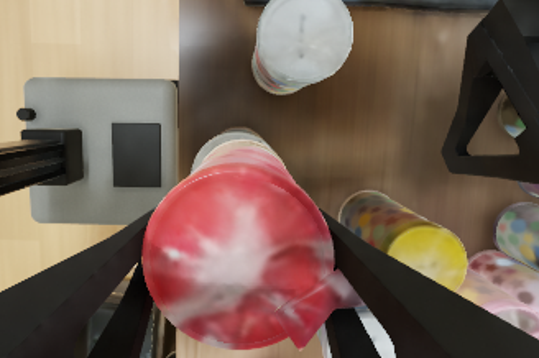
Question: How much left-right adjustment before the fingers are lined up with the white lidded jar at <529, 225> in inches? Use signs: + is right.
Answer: 10.8

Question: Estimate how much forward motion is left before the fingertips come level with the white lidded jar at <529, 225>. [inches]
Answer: 4.4

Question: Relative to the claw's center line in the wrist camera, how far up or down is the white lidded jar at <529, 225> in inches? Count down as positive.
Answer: 4.1

